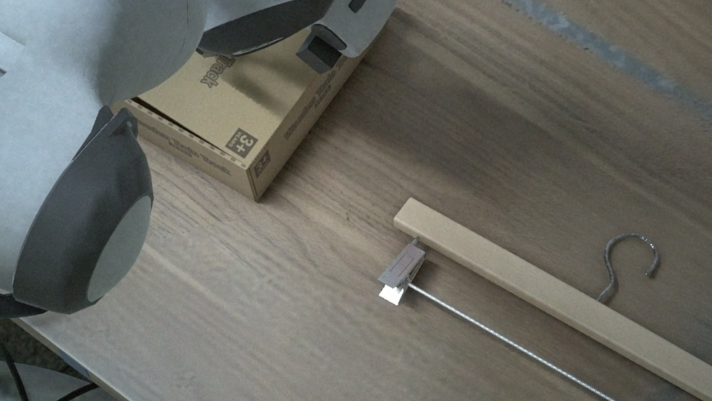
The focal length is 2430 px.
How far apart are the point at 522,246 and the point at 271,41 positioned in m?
0.337

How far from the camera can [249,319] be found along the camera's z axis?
1.954m

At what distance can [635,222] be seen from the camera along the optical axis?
1959 millimetres

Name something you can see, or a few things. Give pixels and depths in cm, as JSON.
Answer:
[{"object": "wooden bar", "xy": [532, 285], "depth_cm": 192.4}]

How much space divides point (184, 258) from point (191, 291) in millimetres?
30

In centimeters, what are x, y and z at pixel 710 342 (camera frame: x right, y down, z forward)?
(27.8, 11.1, 190.7)

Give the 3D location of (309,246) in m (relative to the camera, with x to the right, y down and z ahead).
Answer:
(-0.038, 0.038, 1.977)

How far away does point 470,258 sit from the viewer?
194.0cm

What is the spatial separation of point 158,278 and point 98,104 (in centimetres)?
63.0

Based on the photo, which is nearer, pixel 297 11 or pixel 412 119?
pixel 297 11

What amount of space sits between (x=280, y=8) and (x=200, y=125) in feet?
0.981

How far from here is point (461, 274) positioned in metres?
1.953

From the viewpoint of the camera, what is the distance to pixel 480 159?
1998 millimetres

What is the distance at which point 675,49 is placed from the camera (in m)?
2.026

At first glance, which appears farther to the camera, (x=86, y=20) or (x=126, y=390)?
(x=126, y=390)

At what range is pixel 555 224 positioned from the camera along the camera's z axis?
1.965m

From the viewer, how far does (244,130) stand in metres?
1.958
